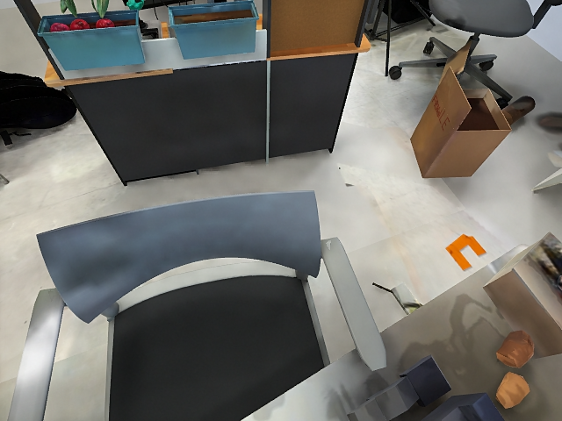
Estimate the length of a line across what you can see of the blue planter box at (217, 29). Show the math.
True size: about 24.3 cm
Edge pixels: (174, 33), (256, 26)
Size in the image = sqrt((256 - 174)^2 + (33 - 26)^2) = 82 px
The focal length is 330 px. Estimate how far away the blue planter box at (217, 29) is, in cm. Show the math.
Depth = focal length * true size / size in the image = 330 * 24.3 / 82 = 97.8 cm
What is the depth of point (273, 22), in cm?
109.0
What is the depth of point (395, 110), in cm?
190.0
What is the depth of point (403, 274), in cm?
137.3
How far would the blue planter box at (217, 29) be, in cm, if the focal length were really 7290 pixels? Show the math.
Depth = focal length * true size / size in the image = 7290 * 24.3 / 82 = 2160.3 cm
